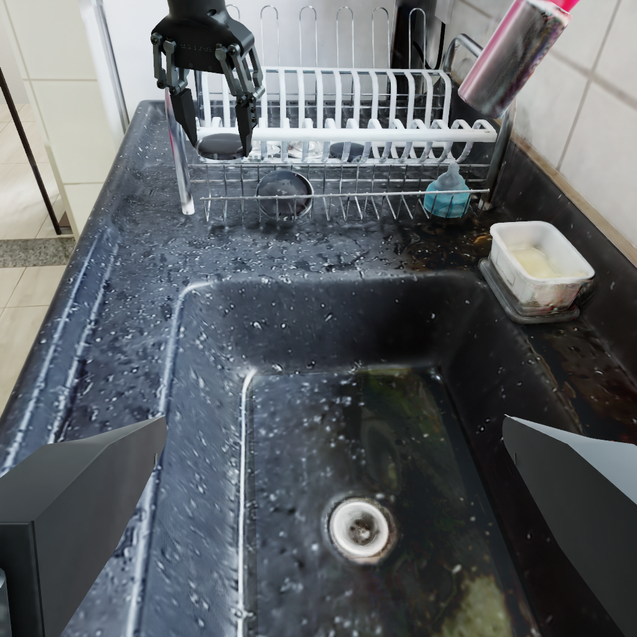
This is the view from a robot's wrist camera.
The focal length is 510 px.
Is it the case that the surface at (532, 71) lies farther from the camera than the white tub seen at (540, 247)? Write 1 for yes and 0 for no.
0

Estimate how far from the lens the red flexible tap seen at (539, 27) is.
around 20.7 centimetres

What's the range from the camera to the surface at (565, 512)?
around 9.3 centimetres

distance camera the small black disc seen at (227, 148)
around 53.3 centimetres

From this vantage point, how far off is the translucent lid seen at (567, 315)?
around 54.0 centimetres

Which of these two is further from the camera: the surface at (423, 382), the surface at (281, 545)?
the surface at (423, 382)

